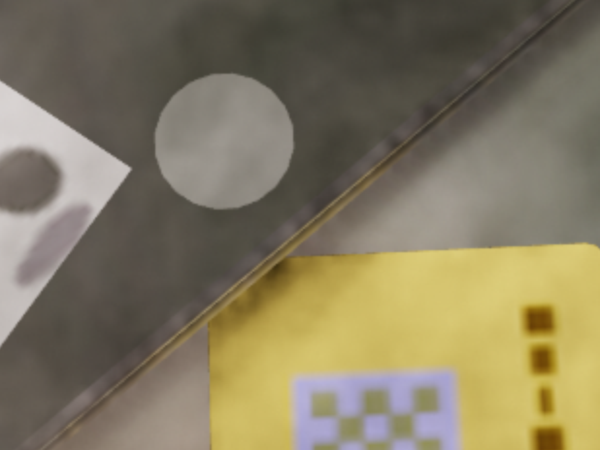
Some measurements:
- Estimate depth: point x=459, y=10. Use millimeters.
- approx. 226 mm
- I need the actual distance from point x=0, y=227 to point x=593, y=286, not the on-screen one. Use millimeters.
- approx. 117 mm
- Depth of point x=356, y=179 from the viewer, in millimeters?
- approx. 224 mm
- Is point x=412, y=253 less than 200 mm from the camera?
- nope
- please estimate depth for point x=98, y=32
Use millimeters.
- approx. 229 mm
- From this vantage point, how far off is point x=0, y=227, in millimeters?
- approx. 224 mm
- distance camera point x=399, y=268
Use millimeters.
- approx. 245 mm
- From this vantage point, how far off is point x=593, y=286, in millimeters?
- approx. 242 mm
